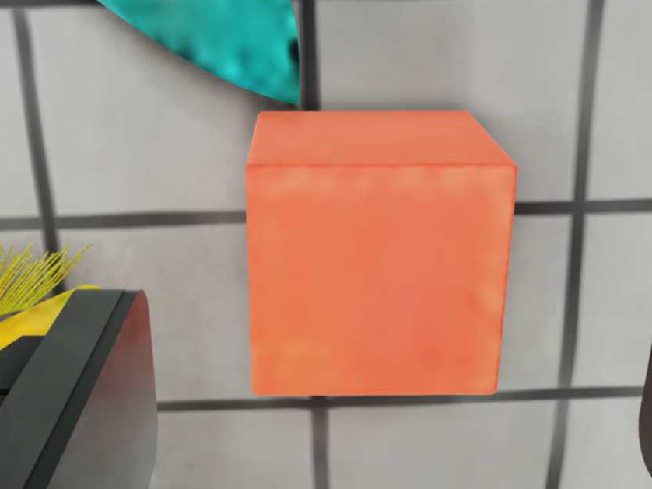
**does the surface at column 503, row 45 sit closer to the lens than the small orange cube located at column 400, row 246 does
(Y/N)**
N

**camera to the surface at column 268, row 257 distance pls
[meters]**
0.114

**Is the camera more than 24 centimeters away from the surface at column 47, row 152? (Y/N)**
N

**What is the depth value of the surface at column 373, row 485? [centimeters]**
17.0

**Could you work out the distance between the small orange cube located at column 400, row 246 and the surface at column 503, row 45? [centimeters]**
4.6

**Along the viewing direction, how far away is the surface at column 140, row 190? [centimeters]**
14.8

